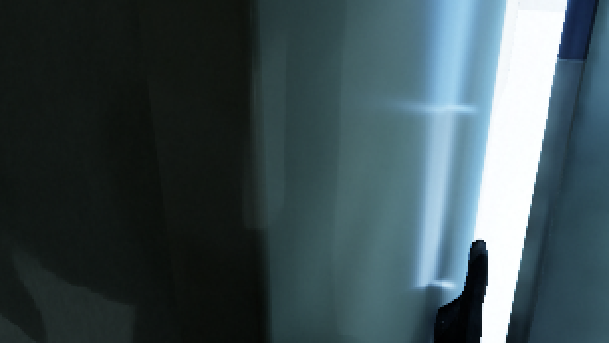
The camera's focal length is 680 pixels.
Prompt: How far away from the viewer does the spot at (135, 112) sit, in mm? Reply in plain English.
Response: About 136 mm.

Prompt: What's the z-distance of the spot at (110, 153) from the camera, in mm? Reply in plain English.
Response: Around 144 mm.

Prompt: camera to the spot at (157, 197) distance pls
In mm, please. Reply in plain English.
Response: I'd say 145 mm.

Prompt: What's the z-distance of the spot at (106, 86) from the camera, in mm? Reply in plain English.
Response: The spot at (106, 86) sits about 136 mm away.

Prompt: In this picture, how far from the camera is the spot at (52, 114), in mm? Reply in plain English.
Response: 145 mm.

Prompt: Estimate the distance between the camera and the spot at (12, 135). In mm, please. Reply in plain English.
Response: Depth: 153 mm.

Prompt: Tell me the distance from the viewpoint to the spot at (74, 80). In mm, please. Reply in plain English.
Response: About 139 mm from the camera.

